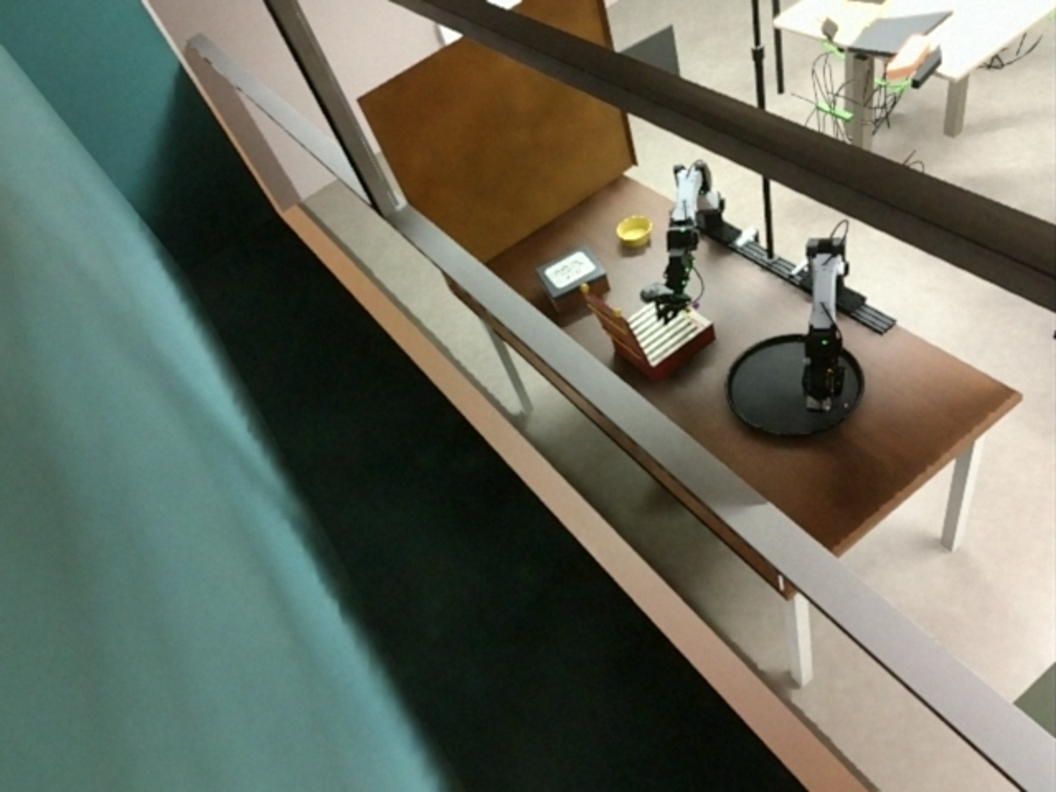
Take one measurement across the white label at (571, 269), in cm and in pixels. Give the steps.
True span: about 14.4 cm
Opposite edges: (551, 280), (588, 260)
Span in the image = sqrt((588 - 551)^2 + (280 - 260)^2) = 42 px
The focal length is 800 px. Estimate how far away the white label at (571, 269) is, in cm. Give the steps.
Distance = focal length * true span / span in the image = 800 * 14.4 / 42 = 274.3 cm
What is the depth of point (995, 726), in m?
1.239
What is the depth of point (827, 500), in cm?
197.5
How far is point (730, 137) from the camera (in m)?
0.811
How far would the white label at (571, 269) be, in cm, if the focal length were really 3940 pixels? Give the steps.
Distance = focal length * true span / span in the image = 3940 * 14.4 / 42 = 1350.9 cm
